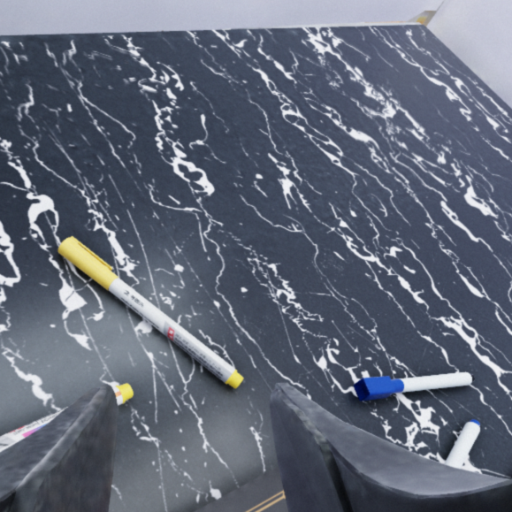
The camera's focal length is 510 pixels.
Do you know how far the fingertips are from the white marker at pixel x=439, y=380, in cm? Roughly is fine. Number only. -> 29
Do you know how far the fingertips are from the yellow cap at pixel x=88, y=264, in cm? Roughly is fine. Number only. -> 20
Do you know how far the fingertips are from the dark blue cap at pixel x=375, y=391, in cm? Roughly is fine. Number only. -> 23
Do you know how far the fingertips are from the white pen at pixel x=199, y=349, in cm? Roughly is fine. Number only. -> 17
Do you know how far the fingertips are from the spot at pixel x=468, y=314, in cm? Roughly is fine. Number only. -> 37
